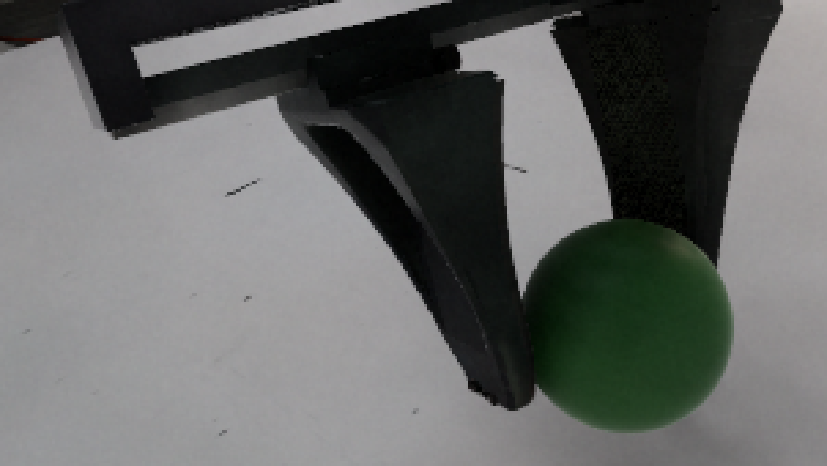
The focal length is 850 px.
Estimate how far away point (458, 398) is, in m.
0.219
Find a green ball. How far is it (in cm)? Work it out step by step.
Location: (666, 333)
Endpoints: (628, 219), (628, 432)
Apparent size = 432 - 219 = 213 px
Actual size ≈ 4.2 cm
Distance from the camera = focal length · actual size / apparent size = 850 · 4.2 / 213 = 16.8 cm
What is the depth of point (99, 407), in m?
0.225
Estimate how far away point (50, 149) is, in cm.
35.9
